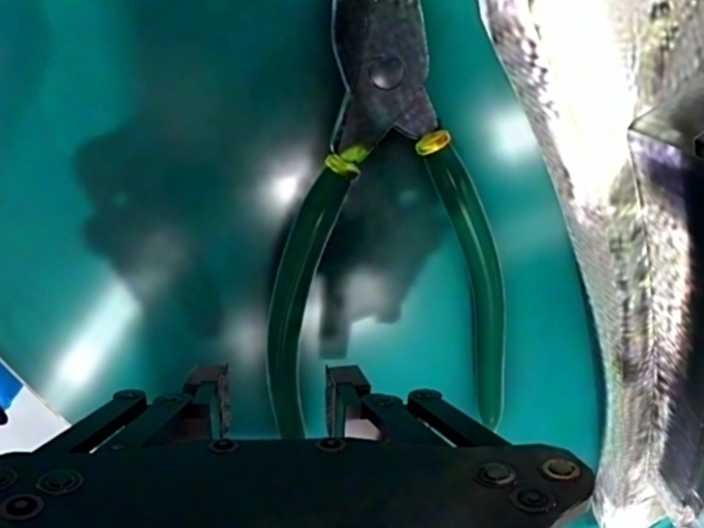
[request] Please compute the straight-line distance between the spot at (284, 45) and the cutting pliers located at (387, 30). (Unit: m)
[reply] ~0.024 meters
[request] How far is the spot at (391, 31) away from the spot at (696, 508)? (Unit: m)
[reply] ~0.189 meters
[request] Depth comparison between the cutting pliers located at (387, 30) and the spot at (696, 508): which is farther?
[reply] the spot at (696, 508)
